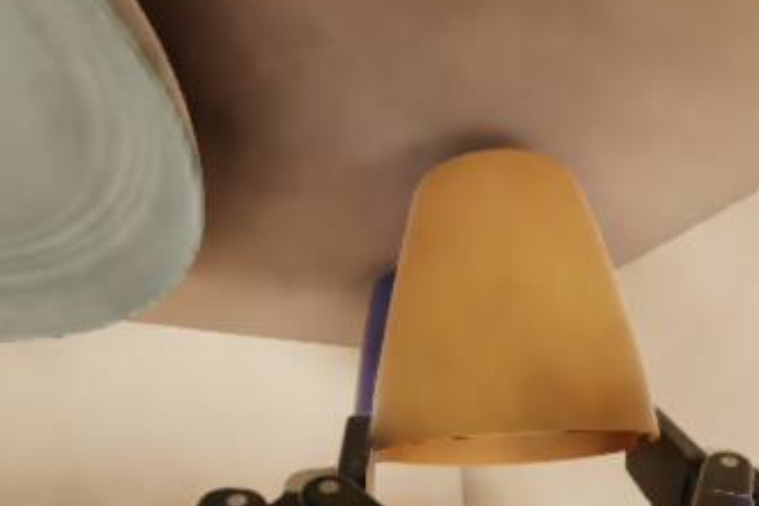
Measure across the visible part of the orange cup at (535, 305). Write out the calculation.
True size: about 6.0 cm
Opposite edges: (389, 314), (625, 300)
Size in the image = sqrt((625 - 389)^2 + (314 - 300)^2) = 236 px
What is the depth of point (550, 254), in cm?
13.4
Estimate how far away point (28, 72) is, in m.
0.119
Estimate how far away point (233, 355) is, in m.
0.324
